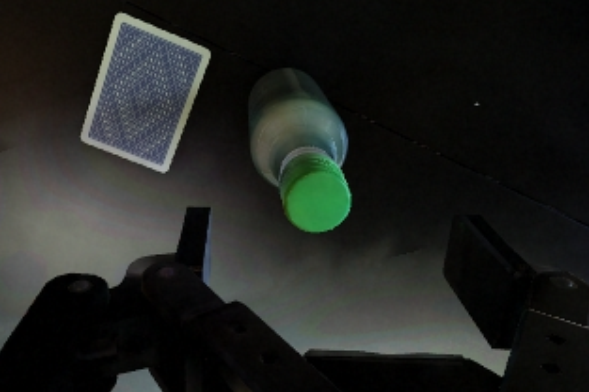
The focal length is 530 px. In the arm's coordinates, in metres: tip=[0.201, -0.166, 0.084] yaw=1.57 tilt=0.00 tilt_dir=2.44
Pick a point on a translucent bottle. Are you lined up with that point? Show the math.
Translucent bottle: pixel (292, 119)
Where the gripper would land: (315, 196)
Gap right in the image ~ -0.004 m
Gap up in the image ~ 0.014 m
Image right, in the arm's axes = (cos(yaw), sin(yaw)) = (cos(1.57), sin(1.57)) = (0.001, 1.000)
Image up, in the arm's axes = (-sin(yaw), cos(yaw)) = (-1.000, 0.001)
Move = gap right * image right + gap up * image up = -0.004 * (0.001, 1.000) + 0.014 * (-1.000, 0.001) = (-0.014, -0.004) m
Goal = tip + move = (0.201, -0.166) + (-0.014, -0.004) = (0.187, -0.170) m
Distance to move = sqrt((-0.014)**2 + (-0.004)**2) = 0.015 m
Lined up (within 0.02 m)? 0.015 < 0.02, so yes
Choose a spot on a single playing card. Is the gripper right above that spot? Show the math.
Single playing card: pixel (160, 80)
Where the gripper would land: (315, 196)
Gap right in the image ~ -0.080 m
Gap up in the image ~ 0.012 m
Image right, in the arm's axes = (cos(yaw), sin(yaw)) = (cos(1.57), sin(1.57)) = (0.001, 1.000)
Image up, in the arm's axes = (-sin(yaw), cos(yaw)) = (-1.000, 0.001)
Move = gap right * image right + gap up * image up = -0.080 * (0.001, 1.000) + 0.012 * (-1.000, 0.001) = (-0.012, -0.080) m
Goal = tip + move = (0.201, -0.166) + (-0.012, -0.080) = (0.189, -0.246) m
Distance to move = sqrt((-0.012)**2 + (-0.080)**2) = 0.081 m
Lined up (within 0.02 m)? 0.081 >= 0.02, so no
